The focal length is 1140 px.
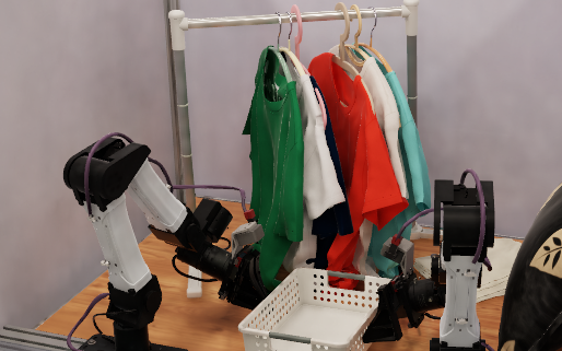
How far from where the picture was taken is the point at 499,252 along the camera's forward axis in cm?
244.0

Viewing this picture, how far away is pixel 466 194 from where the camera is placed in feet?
5.759

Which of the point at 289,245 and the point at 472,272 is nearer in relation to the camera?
the point at 472,272

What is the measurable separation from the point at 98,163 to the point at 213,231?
349 mm

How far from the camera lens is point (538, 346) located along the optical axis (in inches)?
75.94

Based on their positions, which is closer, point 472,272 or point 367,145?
point 472,272

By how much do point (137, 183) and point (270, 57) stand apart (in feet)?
1.956

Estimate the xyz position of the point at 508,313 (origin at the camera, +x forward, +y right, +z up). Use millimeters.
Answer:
(1995, 400, -242)

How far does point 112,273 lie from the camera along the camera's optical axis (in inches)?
80.47

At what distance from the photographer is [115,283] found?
6.747 ft

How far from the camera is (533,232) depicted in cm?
205.2

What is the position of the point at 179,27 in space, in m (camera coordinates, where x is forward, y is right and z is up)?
(2.299, -0.202, 0.295)

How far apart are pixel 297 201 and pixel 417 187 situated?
0.231 metres

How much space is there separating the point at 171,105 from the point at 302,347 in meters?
0.883

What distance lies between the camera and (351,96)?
2347mm

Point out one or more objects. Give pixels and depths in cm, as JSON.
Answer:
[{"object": "white plastic basket", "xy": [323, 335], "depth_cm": 217.3}, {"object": "beige hanger", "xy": [342, 7], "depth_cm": 230.6}, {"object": "metal clothes rail", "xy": [233, 21], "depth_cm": 230.7}]

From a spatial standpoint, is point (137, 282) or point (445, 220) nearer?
point (445, 220)

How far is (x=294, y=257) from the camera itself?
2.315m
